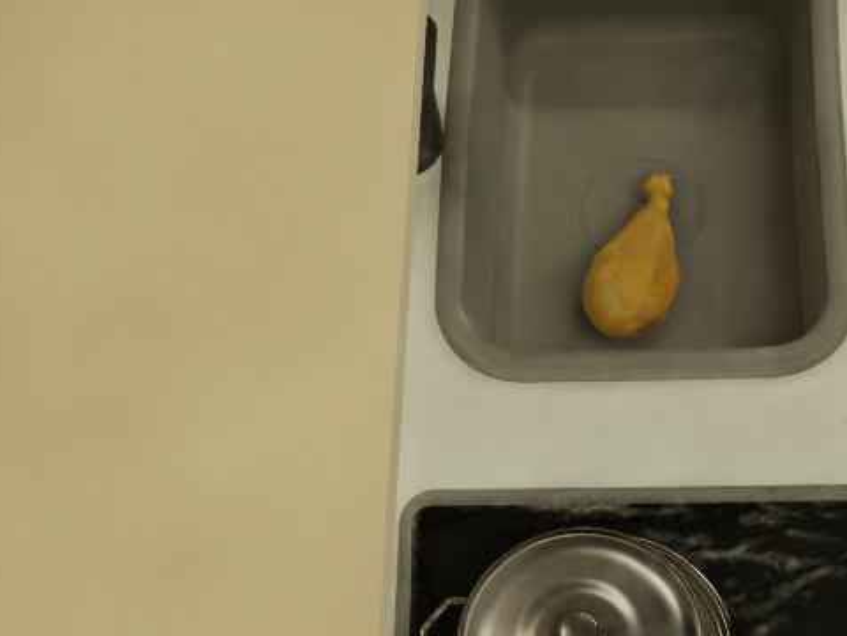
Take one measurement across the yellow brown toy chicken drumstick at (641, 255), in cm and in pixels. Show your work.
True size ≈ 3.7 cm
Opposite edges: (610, 240), (680, 275)
Size in the image = √((680 - 610)² + (275 - 240)²) = 78 px
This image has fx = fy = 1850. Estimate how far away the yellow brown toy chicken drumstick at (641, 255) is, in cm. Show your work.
Depth = focal length · true size / size in the image = 1850 · 3.7 / 78 = 87.8 cm
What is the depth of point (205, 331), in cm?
31.0
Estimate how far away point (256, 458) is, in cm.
29.8
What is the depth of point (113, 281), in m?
0.316
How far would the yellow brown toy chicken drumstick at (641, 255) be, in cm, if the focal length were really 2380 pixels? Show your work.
Depth = focal length · true size / size in the image = 2380 · 3.7 / 78 = 112.9 cm
